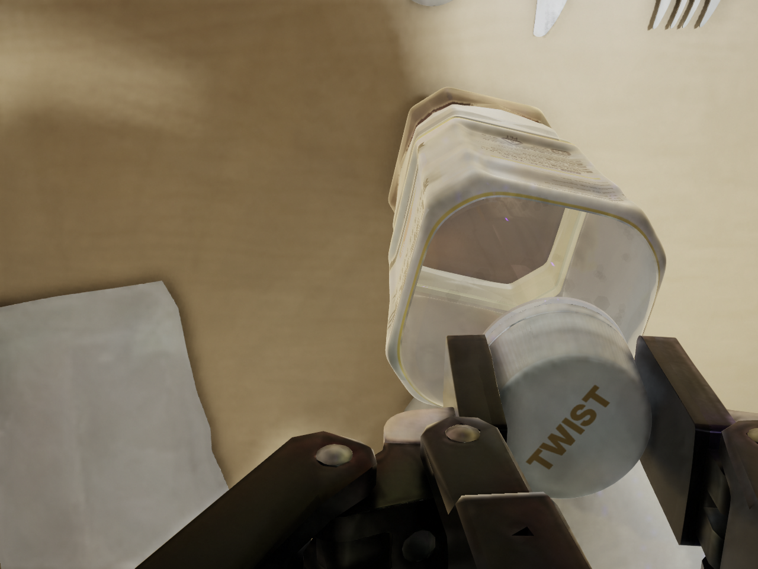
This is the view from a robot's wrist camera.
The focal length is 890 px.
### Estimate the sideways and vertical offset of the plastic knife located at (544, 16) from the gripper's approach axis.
right: 1.1 inches, up: 2.3 inches

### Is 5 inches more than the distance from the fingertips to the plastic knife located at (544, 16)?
no

